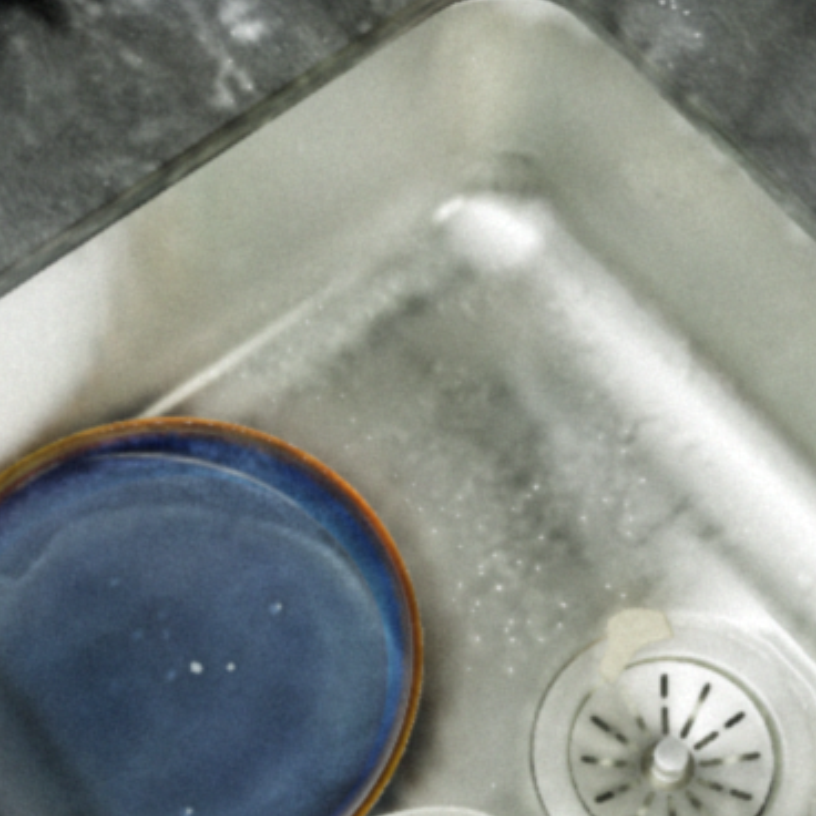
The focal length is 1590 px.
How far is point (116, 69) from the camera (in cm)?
61.8
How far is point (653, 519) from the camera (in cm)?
68.3
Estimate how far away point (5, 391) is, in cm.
64.4
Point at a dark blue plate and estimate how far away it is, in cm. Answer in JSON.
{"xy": [218, 621], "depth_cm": 66.5}
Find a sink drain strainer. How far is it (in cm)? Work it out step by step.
Location: (639, 759)
Edge pixels: (570, 758), (773, 758)
Apparent size = 773 - 570 = 203 px
Physical size ~ 8.2 cm
Distance from the camera = focal length * physical size / apparent size = 1590 * 8.2 / 203 = 64.2 cm
